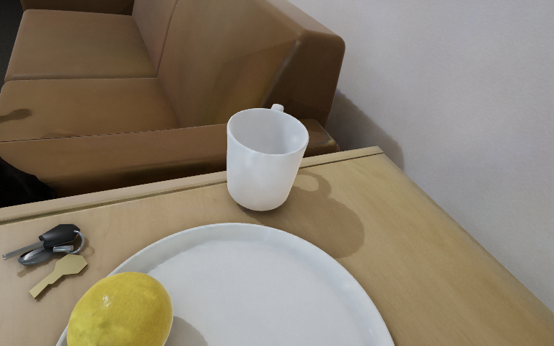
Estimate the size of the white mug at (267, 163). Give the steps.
True size: about 12.2 cm
Opposite edges: (267, 109), (267, 210)
Size in pixels = 210 - 109 = 101 px
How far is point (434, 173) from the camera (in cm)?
66.4
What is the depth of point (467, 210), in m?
0.612
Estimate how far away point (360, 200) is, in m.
0.434
